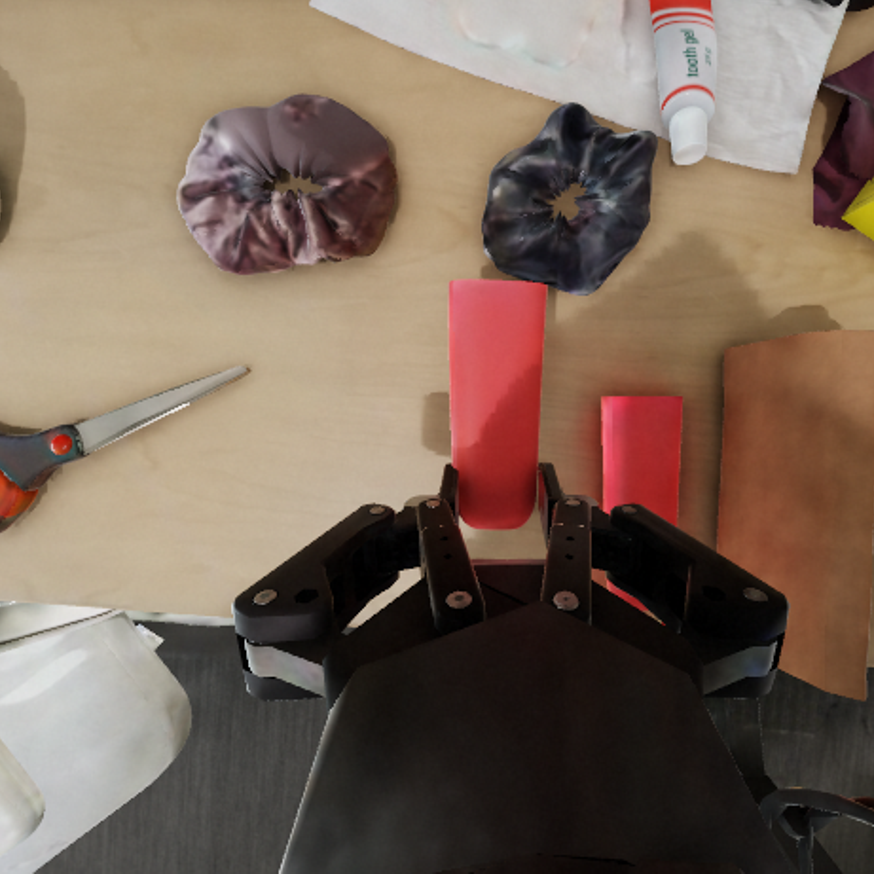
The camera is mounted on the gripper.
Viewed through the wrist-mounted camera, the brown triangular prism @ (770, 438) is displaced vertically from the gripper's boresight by 1.4 cm up.
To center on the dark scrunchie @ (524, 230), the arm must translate right.
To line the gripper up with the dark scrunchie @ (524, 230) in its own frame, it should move 1.4 cm right and 11.4 cm up.
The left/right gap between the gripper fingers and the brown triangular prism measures 13.5 cm right.
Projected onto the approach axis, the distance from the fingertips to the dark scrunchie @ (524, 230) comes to 6.7 cm.
